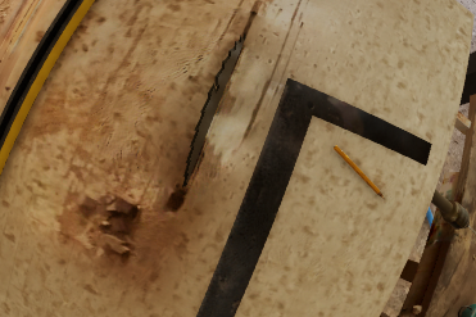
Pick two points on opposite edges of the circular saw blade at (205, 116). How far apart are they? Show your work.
Real span ≈ 18.5 cm
Edge pixels: (184, 170), (236, 41)
Span in the image = √((236 - 184)² + (170 - 41)²) = 139 px
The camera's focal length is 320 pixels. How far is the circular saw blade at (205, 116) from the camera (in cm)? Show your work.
Depth = focal length · real span / span in the image = 320 · 18.5 / 139 = 42.6 cm
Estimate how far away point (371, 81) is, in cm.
46.9
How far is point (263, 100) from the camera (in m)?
0.457
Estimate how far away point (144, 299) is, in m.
0.424
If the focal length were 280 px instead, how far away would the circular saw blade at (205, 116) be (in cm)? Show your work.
Depth = focal length · real span / span in the image = 280 · 18.5 / 139 = 37.3 cm
